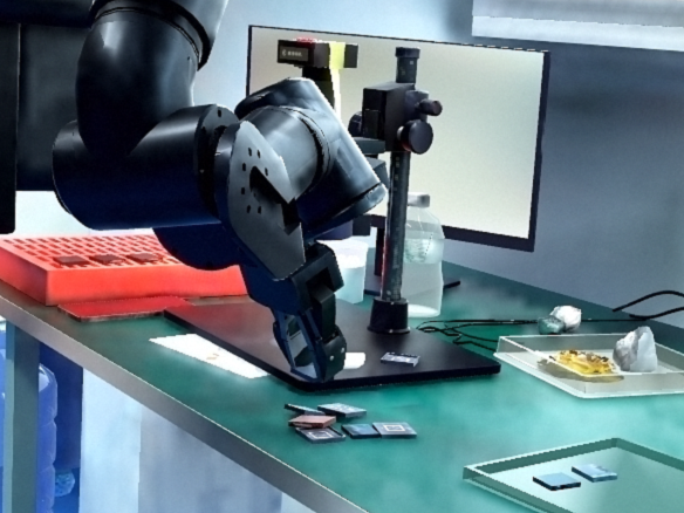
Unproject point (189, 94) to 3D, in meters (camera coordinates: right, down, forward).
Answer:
(-0.100, -0.106, 0.906)

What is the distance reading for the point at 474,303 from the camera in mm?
2025

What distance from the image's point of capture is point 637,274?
7.418 feet

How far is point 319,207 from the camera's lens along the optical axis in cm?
112.3

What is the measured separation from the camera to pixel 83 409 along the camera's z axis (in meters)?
3.012

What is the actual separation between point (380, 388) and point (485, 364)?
14.6 centimetres

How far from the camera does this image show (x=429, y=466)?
49.61 inches

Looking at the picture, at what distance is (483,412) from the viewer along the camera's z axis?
144.9 centimetres

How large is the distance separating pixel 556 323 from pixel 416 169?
35.8cm

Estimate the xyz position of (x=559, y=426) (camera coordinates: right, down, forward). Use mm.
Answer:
(224, 175, 1413)

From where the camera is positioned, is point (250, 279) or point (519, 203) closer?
point (250, 279)

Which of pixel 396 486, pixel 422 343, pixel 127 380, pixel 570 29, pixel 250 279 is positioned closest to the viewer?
pixel 396 486

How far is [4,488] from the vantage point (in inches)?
84.29

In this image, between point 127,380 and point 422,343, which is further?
point 422,343

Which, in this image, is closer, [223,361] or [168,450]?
[223,361]

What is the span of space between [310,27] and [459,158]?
3.843ft

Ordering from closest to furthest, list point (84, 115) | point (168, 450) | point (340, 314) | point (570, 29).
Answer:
point (84, 115)
point (340, 314)
point (570, 29)
point (168, 450)

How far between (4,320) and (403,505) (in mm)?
1944

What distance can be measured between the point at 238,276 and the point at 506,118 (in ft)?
1.451

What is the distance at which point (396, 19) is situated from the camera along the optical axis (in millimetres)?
2810

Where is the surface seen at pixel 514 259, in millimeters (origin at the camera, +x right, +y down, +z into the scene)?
(317, 5, 2524)

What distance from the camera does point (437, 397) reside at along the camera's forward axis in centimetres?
149.8

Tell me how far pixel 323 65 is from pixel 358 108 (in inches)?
20.43
